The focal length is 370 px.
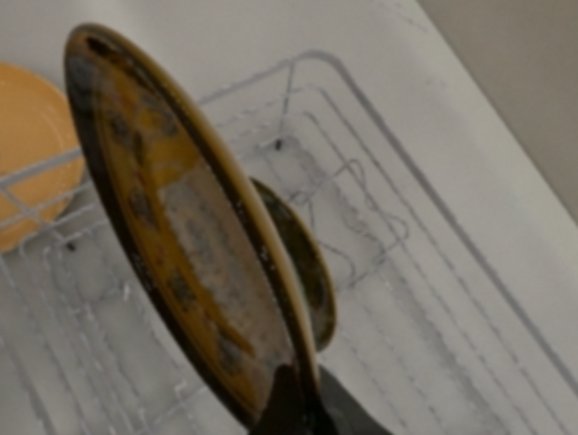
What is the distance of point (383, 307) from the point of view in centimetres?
37.8

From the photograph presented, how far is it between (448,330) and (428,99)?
0.285 meters

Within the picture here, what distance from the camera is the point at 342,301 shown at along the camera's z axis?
37.0cm

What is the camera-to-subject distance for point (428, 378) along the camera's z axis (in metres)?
0.363

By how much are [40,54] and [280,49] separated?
0.266m

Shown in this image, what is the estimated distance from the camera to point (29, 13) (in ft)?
1.325

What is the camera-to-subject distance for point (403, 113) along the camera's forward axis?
467mm

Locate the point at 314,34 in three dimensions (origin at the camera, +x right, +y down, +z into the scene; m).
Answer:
(0.030, -0.230, 0.479)

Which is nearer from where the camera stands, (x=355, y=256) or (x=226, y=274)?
(x=226, y=274)

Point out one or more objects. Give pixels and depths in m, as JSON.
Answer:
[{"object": "small brown plate", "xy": [246, 289], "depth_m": 0.119}]

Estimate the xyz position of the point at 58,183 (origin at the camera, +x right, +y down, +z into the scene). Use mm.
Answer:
(-220, -31, 341)

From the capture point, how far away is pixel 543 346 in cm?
27.5

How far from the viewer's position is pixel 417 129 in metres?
0.463

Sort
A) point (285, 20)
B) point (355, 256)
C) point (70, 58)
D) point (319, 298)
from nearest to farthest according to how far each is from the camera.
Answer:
point (70, 58), point (319, 298), point (355, 256), point (285, 20)

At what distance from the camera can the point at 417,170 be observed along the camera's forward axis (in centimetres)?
29.7

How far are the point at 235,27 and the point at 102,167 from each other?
1.169 feet
